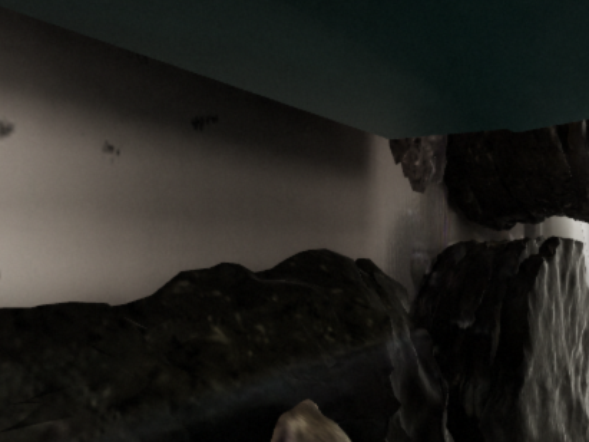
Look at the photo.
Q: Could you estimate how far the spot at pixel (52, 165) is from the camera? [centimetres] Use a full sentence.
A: The camera is separated from the spot at pixel (52, 165) by 14.6 cm.
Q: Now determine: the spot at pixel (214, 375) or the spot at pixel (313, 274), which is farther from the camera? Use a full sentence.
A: Of the spot at pixel (214, 375) and the spot at pixel (313, 274), the camera is farther from the spot at pixel (313, 274).
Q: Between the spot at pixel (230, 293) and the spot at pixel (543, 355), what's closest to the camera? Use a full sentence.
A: Of the spot at pixel (230, 293) and the spot at pixel (543, 355), the shallower in depth is the spot at pixel (230, 293).
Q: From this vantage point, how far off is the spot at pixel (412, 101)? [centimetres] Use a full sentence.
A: Seen from the camera, the spot at pixel (412, 101) lies at a depth of 15.5 cm.
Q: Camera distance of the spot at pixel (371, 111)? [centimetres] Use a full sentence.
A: The image puts the spot at pixel (371, 111) at a depth of 17.3 cm.
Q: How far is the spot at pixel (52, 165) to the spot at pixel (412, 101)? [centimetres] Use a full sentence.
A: As the crow flies, the spot at pixel (52, 165) to the spot at pixel (412, 101) is 11.6 cm.
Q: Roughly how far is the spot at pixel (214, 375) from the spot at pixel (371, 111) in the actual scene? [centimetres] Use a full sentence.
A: From the spot at pixel (214, 375) to the spot at pixel (371, 111) it is 11.0 cm.
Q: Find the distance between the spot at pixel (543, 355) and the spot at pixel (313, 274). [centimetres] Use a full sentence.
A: Measured in 3D, the distance from the spot at pixel (543, 355) to the spot at pixel (313, 274) is 14.6 cm.
